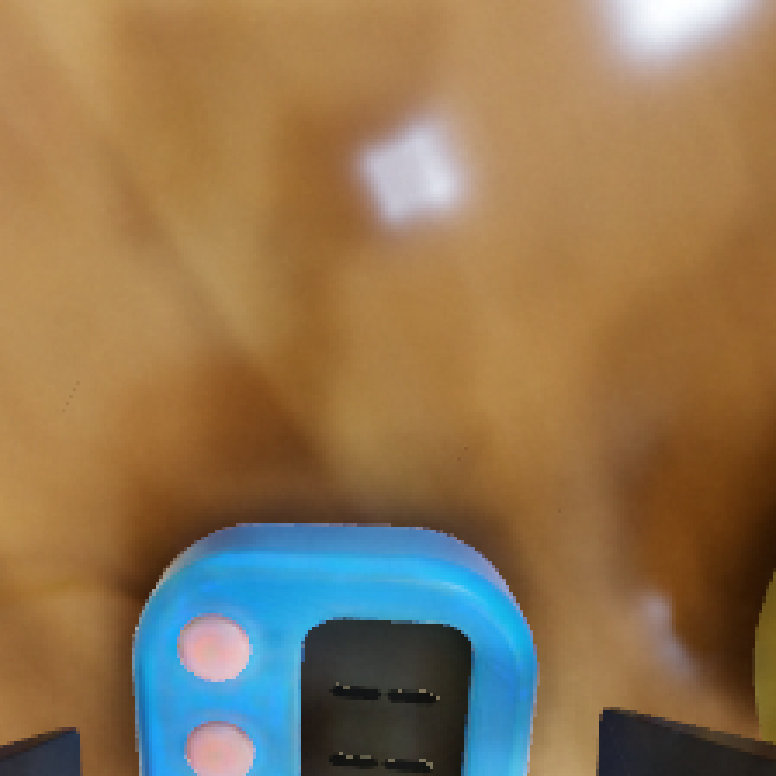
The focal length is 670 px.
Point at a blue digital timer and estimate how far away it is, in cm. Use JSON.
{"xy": [355, 704], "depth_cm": 10.1}
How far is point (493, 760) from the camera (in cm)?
10.0
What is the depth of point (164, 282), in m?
0.098
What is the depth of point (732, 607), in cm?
11.2
